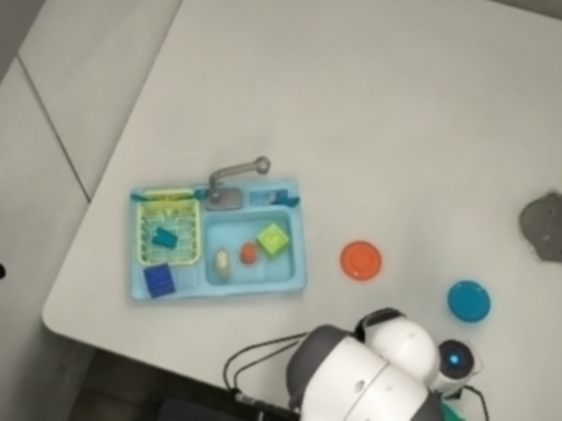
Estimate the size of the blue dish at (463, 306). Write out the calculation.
True size ≈ 9.9 cm
Endpoints: (469, 280), (469, 323)
Apparent size = 323 - 280 = 43 px
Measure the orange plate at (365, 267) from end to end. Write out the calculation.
True size ≈ 9.7 cm
Endpoints: (340, 260), (381, 260)
Apparent size = 381 - 340 = 41 px
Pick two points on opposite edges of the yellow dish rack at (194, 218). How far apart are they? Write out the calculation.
True size ≈ 14.1 cm
Endpoints: (136, 227), (199, 227)
Apparent size = 199 - 136 = 63 px
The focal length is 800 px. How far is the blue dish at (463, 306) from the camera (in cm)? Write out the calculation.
Depth = focal length · true size / apparent size = 800 · 9.9 / 43 = 184.2 cm
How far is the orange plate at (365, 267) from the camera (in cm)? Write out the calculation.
Depth = focal length · true size / apparent size = 800 · 9.7 / 41 = 189.3 cm
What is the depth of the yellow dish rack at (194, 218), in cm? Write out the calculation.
Depth = focal length · true size / apparent size = 800 · 14.1 / 63 = 179.0 cm
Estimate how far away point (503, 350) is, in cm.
180.7
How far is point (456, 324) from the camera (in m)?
1.828
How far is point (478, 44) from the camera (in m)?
2.136
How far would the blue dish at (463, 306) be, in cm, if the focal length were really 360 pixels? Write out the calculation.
Depth = focal length · true size / apparent size = 360 · 9.9 / 43 = 82.9 cm
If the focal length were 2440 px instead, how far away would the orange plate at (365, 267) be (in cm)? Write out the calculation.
Depth = focal length · true size / apparent size = 2440 · 9.7 / 41 = 577.3 cm
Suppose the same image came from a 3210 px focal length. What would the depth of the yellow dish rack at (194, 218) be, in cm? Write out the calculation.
Depth = focal length · true size / apparent size = 3210 · 14.1 / 63 = 718.4 cm
